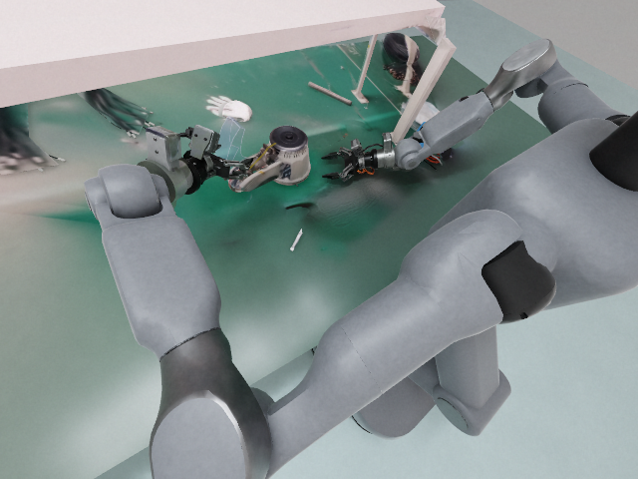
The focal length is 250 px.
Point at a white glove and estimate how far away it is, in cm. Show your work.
Location: (243, 115)
Edge pixels: (224, 106), (251, 115)
Size in the image = sqrt((251 - 224)^2 + (115 - 106)^2) = 28 px
Real size ≈ 11.5 cm
Depth = focal length * real size / size in the image = 250 * 11.5 / 28 = 102.7 cm
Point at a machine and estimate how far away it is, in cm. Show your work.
Location: (281, 166)
Edge pixels: (270, 132), (275, 181)
Size in the image = sqrt((275 - 270)^2 + (181 - 132)^2) = 49 px
Real size ≈ 15.2 cm
Depth = focal length * real size / size in the image = 250 * 15.2 / 49 = 77.6 cm
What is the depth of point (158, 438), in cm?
21.2
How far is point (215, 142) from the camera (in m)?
0.483
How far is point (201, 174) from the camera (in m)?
0.473
